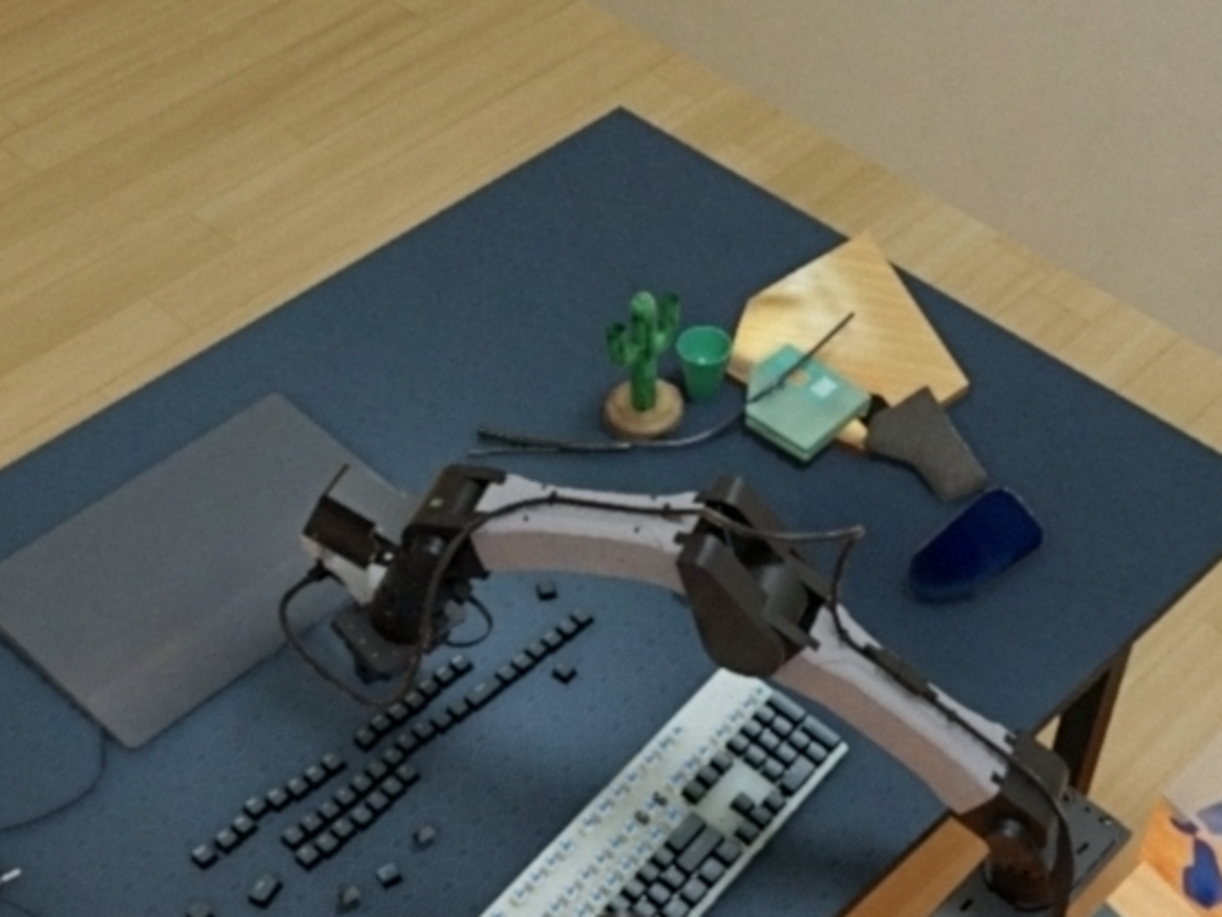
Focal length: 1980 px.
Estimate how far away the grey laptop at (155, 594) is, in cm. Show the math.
Actual span ≈ 35.3 cm
Endpoints: (44, 673), (353, 455)
Span in pixels = √((353 - 44)² + (673 - 455)²) = 378 px
Distance = focal length · actual span / span in pixels = 1980 · 35.3 / 378 = 184.9 cm
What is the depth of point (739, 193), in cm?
220.8
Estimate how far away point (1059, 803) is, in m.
1.561
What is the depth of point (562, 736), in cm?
172.6
